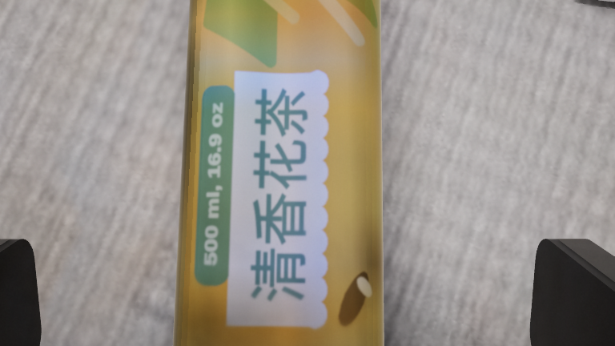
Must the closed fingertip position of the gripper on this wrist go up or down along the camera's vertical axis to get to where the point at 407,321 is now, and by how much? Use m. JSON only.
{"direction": "down", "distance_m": 0.033}

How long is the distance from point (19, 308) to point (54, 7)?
16.5 cm

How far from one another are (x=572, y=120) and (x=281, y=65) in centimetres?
12.2

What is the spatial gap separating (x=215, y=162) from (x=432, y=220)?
0.303 feet

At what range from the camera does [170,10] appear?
22.8 centimetres

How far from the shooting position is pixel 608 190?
219mm

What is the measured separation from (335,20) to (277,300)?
0.258ft

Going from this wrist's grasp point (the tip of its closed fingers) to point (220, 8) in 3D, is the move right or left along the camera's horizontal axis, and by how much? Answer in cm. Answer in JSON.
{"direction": "left", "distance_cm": 2.1}

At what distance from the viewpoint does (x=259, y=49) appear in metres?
0.17

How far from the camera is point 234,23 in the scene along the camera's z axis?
166 millimetres

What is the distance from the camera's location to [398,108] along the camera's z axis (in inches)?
8.78

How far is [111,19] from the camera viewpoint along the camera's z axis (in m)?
0.23

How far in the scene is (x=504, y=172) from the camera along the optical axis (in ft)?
0.72

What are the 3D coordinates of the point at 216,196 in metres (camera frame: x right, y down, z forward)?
(-0.024, 0.006, 0.158)

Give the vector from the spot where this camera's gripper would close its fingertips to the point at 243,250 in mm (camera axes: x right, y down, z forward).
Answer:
(-13, 1, 48)

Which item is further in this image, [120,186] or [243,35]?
[120,186]

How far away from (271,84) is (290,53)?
10 millimetres

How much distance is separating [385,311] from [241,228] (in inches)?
3.06

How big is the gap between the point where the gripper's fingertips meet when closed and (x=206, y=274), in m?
0.05

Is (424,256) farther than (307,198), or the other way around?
(424,256)

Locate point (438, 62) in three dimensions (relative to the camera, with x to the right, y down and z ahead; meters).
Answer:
(0.050, -0.042, 0.226)

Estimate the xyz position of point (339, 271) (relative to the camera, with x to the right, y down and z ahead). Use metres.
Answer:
(0.008, 0.026, 0.155)

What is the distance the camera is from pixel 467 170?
219mm

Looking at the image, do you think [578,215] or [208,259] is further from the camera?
[578,215]

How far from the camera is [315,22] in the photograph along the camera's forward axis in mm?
167
